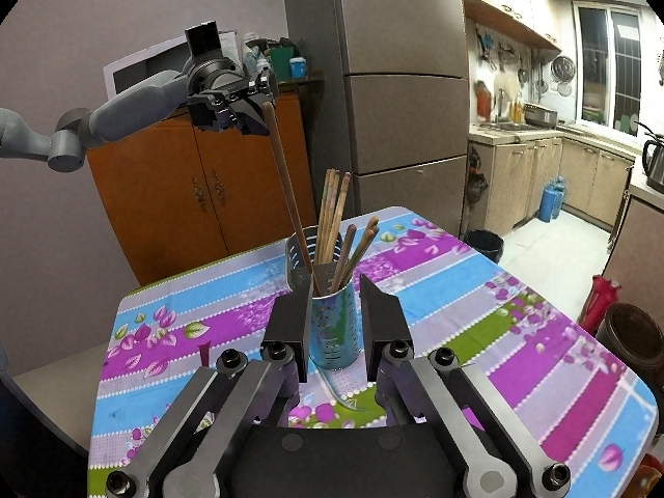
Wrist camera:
Checking the brown wooden chopstick at (278, 158) against the spot at pixel (193, 350), the one with less depth is the brown wooden chopstick at (278, 158).
The depth at the spot at pixel (453, 113) is 951 mm.
Checking the spot at pixel (139, 319) against the spot at pixel (108, 402), the one with less depth is the spot at pixel (108, 402).
Of the spot at pixel (543, 322) and the spot at pixel (421, 141), the one in front from the camera's view is the spot at pixel (543, 322).
The camera is separated from the spot at pixel (538, 269) by 1475 mm.
The spot at pixel (543, 322) and the spot at pixel (139, 319) are 751 mm apart.
